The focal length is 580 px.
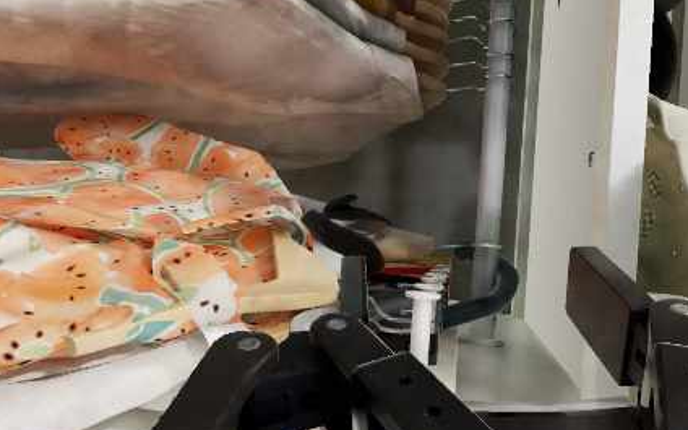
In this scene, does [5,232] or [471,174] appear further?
[471,174]

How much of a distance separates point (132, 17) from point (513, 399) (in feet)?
1.390

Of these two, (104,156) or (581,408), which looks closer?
(581,408)

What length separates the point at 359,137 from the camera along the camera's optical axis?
79.2cm

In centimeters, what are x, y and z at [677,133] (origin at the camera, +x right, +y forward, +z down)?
(18.8, 33.0, -4.5)

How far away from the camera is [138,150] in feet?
2.180

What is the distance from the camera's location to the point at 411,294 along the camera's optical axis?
0.334m

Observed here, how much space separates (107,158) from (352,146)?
1.102ft

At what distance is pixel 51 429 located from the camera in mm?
318

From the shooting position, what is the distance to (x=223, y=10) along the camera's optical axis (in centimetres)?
49.1

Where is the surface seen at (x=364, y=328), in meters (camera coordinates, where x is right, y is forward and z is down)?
(0.004, 0.121, 0.024)

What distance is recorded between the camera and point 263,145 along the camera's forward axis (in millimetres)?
817

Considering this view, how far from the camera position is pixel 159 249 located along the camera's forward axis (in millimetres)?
398

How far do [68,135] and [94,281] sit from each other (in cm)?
36.4

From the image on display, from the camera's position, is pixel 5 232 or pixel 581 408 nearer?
pixel 581 408

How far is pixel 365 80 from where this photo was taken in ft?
1.961

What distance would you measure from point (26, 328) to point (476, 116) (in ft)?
2.524

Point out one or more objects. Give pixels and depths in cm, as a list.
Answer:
- dark blue curved tube (505, 268): 63.4 cm
- wooden hanger (430, 12): 62.4 cm
